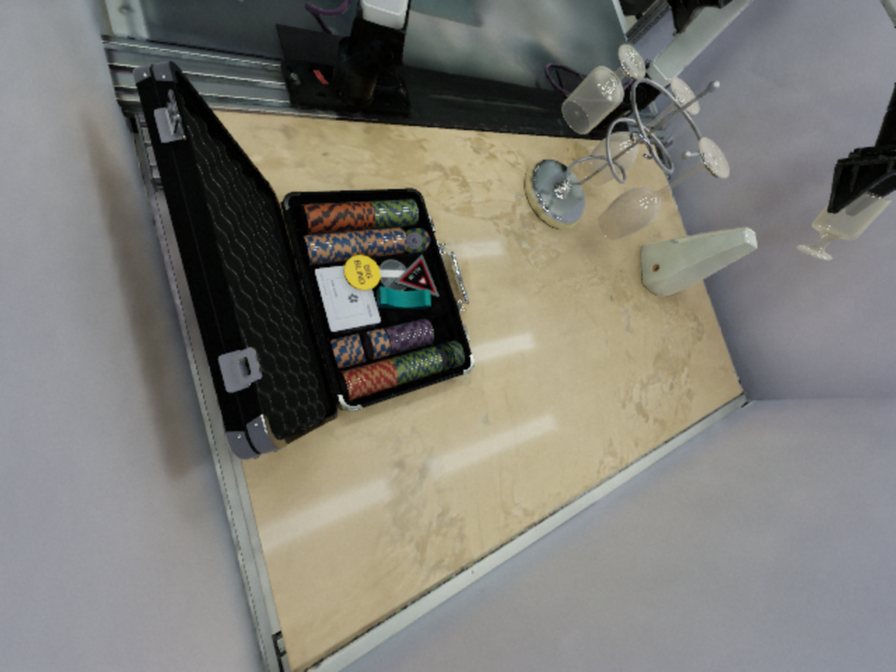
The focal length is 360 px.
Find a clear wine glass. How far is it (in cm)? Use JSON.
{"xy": [595, 95], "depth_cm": 56.8}
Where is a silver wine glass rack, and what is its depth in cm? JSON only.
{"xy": [546, 202], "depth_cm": 71.3}
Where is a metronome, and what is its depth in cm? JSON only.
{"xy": [662, 268], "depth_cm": 79.5}
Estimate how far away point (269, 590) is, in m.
0.425
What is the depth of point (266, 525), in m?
0.420
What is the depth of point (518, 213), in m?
0.705
